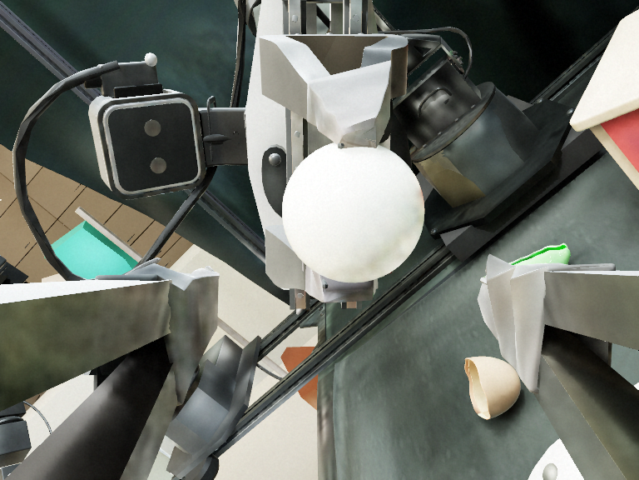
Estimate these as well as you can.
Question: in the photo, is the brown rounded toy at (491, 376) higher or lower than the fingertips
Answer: lower

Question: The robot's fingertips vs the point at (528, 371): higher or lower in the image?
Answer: higher

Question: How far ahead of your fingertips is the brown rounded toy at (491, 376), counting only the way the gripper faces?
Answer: ~22.2 cm

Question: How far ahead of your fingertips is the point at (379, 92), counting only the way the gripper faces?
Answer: ~4.6 cm

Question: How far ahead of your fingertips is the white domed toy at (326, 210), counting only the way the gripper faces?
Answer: ~1.5 cm

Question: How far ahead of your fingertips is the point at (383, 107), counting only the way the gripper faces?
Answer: ~4.1 cm

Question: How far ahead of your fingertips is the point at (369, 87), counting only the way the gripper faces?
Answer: ~5.0 cm

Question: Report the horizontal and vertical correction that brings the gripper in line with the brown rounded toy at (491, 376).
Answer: right by 11.8 cm, down by 18.0 cm

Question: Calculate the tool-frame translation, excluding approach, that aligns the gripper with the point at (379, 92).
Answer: right by 1.0 cm, up by 3.6 cm

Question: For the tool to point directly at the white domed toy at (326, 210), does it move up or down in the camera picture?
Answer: up

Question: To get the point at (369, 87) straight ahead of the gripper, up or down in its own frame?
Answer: up

